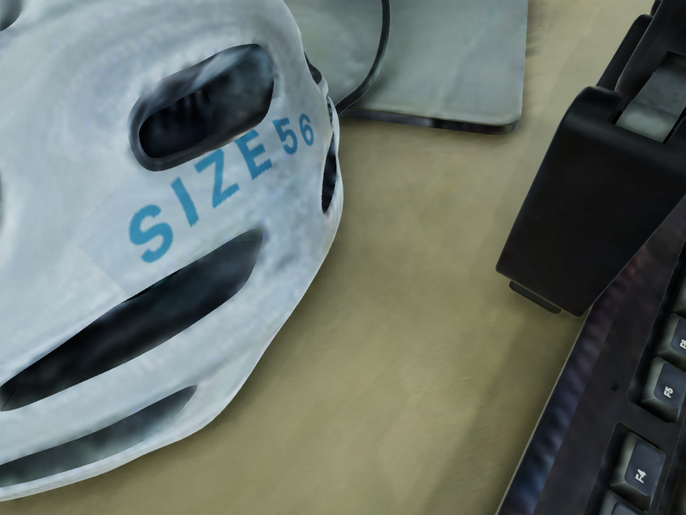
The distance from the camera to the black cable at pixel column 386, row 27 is 256 millimeters.
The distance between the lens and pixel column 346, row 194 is 226 millimeters.
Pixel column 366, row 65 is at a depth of 273 millimeters.
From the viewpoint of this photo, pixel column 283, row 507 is 148 millimeters away.
